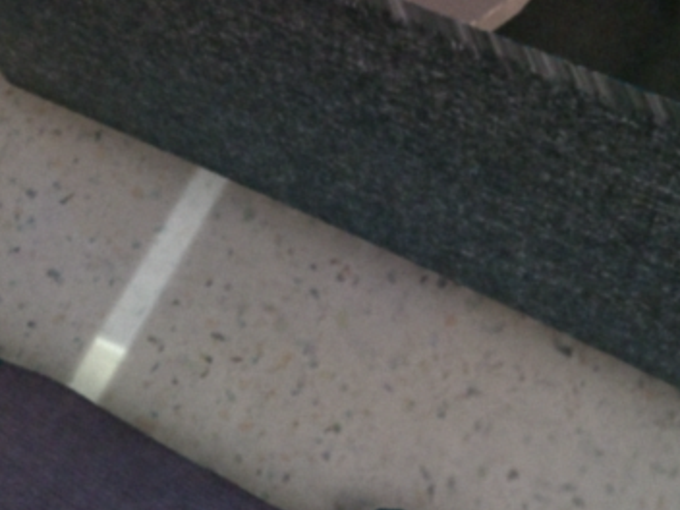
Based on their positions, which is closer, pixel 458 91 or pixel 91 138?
pixel 458 91

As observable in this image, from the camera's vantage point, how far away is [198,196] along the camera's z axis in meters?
0.295

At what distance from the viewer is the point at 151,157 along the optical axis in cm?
30.1

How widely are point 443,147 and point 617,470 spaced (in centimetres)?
9.7

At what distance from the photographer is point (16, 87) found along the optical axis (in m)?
0.314

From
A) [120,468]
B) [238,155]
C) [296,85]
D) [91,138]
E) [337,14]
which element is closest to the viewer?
[337,14]

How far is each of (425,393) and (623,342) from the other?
0.165ft

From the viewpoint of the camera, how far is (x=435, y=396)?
0.265m

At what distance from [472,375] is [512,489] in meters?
0.030

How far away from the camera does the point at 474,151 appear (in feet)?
0.667

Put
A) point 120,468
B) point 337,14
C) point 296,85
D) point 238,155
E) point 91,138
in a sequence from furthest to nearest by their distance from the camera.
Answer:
point 91,138 → point 238,155 → point 120,468 → point 296,85 → point 337,14

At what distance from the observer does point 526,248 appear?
0.230m

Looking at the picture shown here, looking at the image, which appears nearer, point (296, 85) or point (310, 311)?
point (296, 85)

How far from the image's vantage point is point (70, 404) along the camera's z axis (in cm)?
26.0

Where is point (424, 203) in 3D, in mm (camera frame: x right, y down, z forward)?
(19, -11, 238)

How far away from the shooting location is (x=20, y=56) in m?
0.291

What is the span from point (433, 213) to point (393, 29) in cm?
6.9

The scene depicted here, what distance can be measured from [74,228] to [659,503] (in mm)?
167

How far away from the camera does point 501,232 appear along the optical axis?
0.229m

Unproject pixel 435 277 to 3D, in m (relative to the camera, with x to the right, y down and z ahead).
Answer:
(0.025, 0.006, 0.279)

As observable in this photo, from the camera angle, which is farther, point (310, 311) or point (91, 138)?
point (91, 138)

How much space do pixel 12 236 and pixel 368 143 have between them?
117 mm

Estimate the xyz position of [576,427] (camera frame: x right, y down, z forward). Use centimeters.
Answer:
(5.8, 4.2, 25.9)
